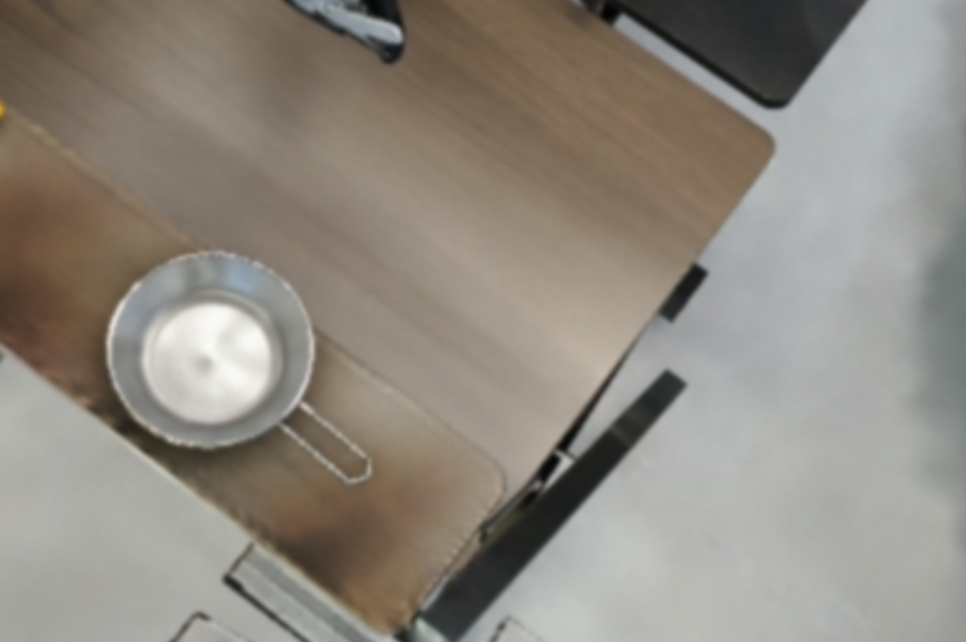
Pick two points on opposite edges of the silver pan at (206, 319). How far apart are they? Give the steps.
Actual size: about 12.6 cm
Opposite edges: (229, 446), (269, 269)
Size in the image = sqrt((269 - 229)^2 + (446 - 269)^2) = 181 px
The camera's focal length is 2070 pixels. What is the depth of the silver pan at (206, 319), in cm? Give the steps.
Depth = focal length * actual size / size in the image = 2070 * 12.6 / 181 = 144.1 cm
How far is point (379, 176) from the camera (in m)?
1.610
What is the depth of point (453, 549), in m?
1.359
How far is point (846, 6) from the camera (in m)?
1.707
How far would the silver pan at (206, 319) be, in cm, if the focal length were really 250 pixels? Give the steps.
Depth = focal length * actual size / size in the image = 250 * 12.6 / 181 = 17.4 cm
